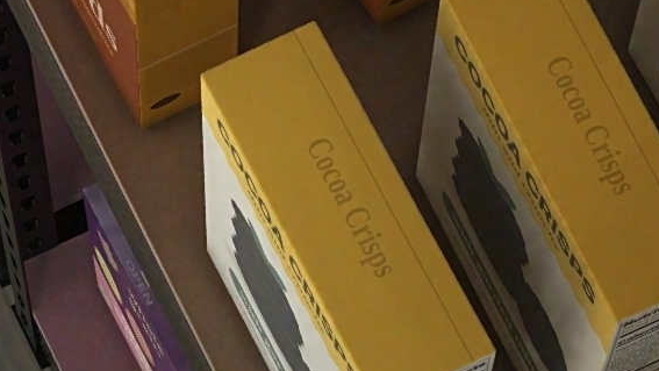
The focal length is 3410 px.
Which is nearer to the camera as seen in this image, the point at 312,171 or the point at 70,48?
the point at 312,171

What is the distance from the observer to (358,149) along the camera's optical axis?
123.0cm

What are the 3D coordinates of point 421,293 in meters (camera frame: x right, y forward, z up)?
(0.033, 1.212, -0.038)

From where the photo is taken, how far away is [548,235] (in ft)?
4.113

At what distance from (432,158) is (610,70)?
0.523ft

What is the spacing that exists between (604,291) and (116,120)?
0.987 ft

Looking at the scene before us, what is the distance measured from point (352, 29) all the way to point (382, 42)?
1.4 centimetres

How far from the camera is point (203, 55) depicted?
4.590 feet

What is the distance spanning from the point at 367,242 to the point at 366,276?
13 mm

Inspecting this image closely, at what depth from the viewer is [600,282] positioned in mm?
1217

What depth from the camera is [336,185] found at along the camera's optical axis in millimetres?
1225

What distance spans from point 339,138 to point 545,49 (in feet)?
0.274

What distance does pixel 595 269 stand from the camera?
1218mm

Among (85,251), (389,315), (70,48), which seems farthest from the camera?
(85,251)

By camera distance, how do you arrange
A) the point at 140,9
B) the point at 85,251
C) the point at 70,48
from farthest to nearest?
the point at 85,251 > the point at 70,48 > the point at 140,9

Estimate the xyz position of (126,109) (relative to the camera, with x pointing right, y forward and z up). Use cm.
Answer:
(-8.6, 144.3, 3.2)

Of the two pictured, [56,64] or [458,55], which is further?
[56,64]

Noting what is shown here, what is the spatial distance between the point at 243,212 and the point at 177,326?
183 mm

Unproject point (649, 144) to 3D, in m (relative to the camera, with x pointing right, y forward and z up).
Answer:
(0.115, 1.235, 0.015)

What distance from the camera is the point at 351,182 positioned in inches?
48.26

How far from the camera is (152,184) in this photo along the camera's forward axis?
1.432 m

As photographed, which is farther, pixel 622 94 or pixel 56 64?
pixel 56 64

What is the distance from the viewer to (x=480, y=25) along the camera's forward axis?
1.250 meters
